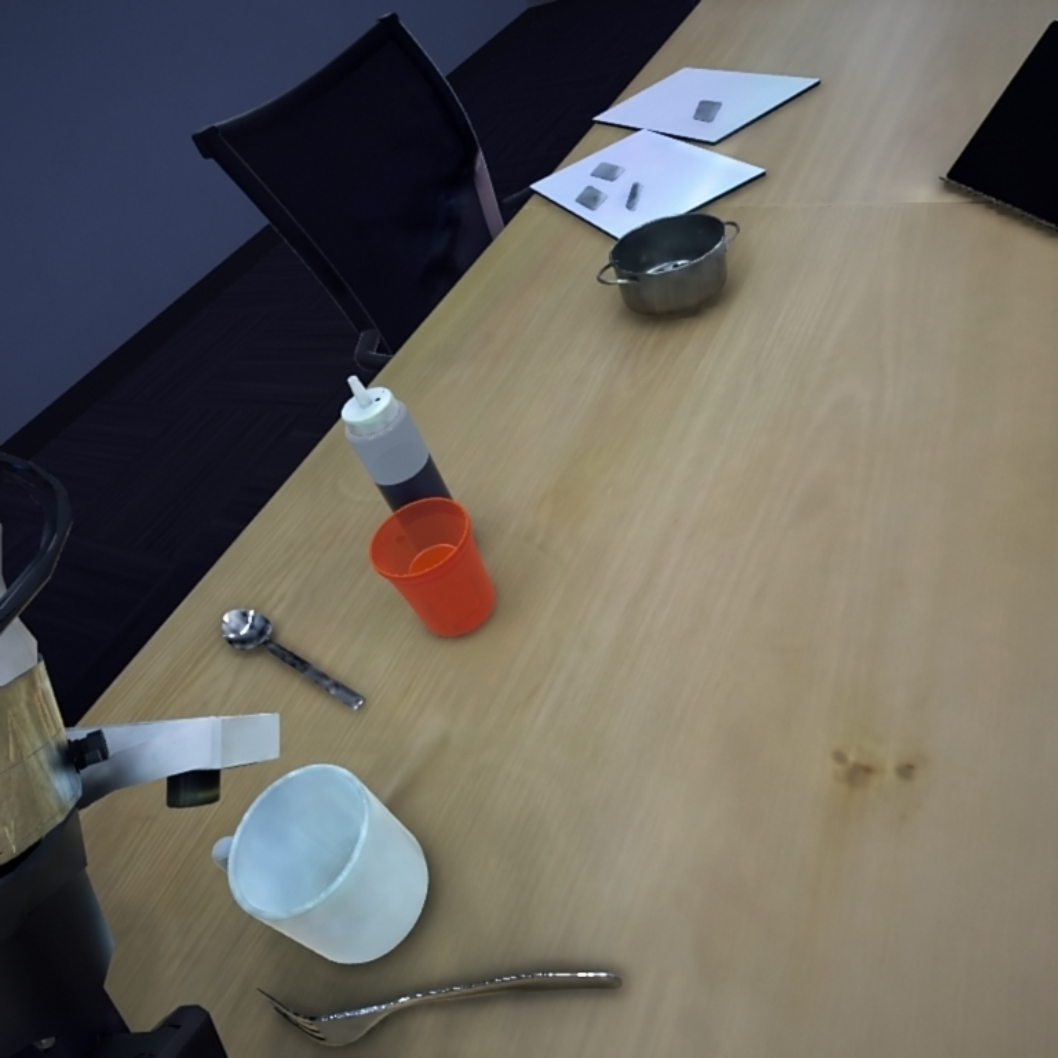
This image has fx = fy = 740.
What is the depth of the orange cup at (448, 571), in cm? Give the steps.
True size ≈ 10.2 cm
Edge pixels: (395, 512), (487, 614)
Apparent size = √((487 - 395)² + (614 - 512)²) = 137 px
Depth = focal length × true size / apparent size = 740 × 10.2 / 137 = 55.1 cm
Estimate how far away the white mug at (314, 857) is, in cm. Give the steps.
True size ≈ 11.0 cm
Edge pixels: (256, 799), (399, 942)
Apparent size = √((399 - 256)² + (942 - 799)²) = 202 px
Depth = focal length × true size / apparent size = 740 × 11.0 / 202 = 40.3 cm
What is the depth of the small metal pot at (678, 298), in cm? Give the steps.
True size ≈ 12.6 cm
Edge pixels: (611, 248), (727, 278)
Apparent size = √((727 - 611)² + (278 - 248)²) = 120 px
Depth = focal length × true size / apparent size = 740 × 12.6 / 120 = 77.7 cm
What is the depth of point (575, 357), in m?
0.771
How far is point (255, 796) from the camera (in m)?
0.513
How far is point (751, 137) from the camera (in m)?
1.015
